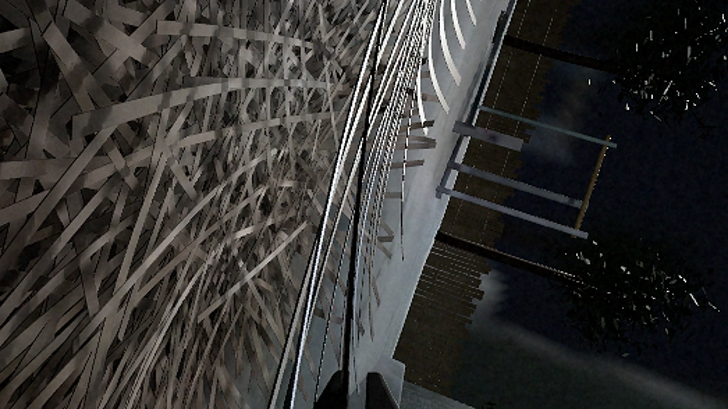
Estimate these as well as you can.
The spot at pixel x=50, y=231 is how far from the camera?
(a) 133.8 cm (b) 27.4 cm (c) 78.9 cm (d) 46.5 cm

b

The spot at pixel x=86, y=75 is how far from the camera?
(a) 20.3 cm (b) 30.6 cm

a

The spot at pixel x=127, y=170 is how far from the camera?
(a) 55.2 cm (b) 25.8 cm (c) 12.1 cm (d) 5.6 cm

b

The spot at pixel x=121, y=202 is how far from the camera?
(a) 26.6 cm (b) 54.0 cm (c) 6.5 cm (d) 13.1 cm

a

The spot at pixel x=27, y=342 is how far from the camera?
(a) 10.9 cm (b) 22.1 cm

b

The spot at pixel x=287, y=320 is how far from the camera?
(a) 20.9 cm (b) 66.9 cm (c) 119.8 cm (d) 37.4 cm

b

